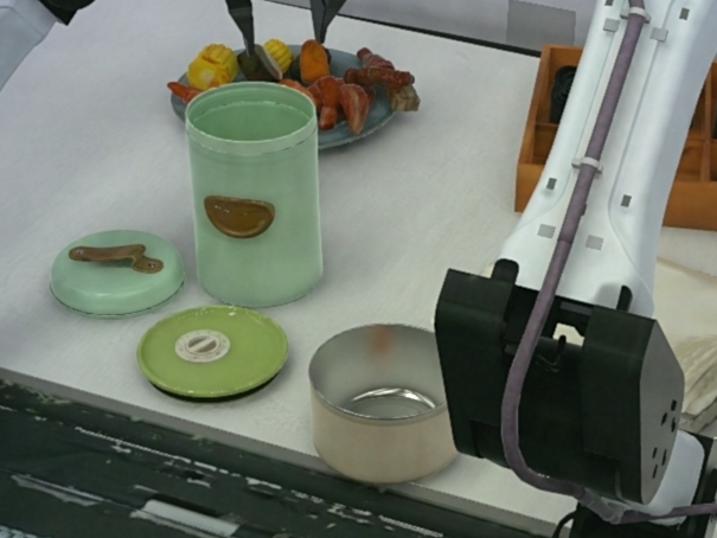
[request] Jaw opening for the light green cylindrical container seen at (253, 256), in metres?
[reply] 0.10
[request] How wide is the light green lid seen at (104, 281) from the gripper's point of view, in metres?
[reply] 0.11
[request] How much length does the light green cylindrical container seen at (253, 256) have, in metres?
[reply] 0.19
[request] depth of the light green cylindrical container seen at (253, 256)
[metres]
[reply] 1.28
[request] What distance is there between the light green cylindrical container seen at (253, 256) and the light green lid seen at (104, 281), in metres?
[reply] 0.13
